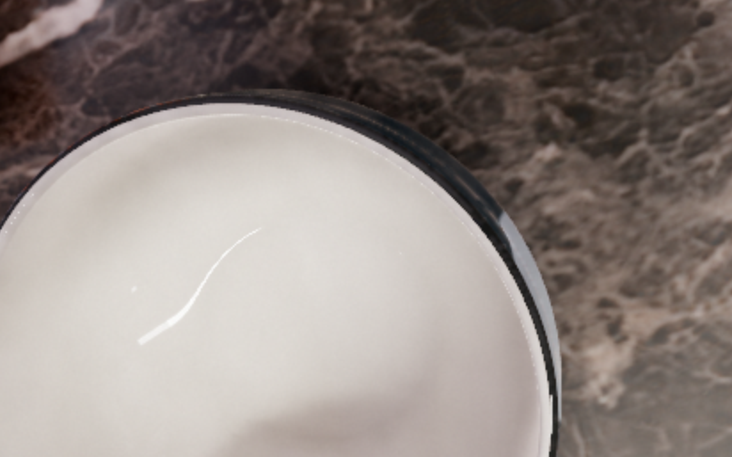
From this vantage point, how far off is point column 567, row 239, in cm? 19.9 centimeters
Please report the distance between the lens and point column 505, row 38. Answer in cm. 19.4 centimeters
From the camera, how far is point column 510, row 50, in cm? 19.5 centimeters
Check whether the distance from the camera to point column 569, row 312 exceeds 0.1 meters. yes
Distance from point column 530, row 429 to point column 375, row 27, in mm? 96 millimeters
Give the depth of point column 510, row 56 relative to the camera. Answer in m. 0.195 meters
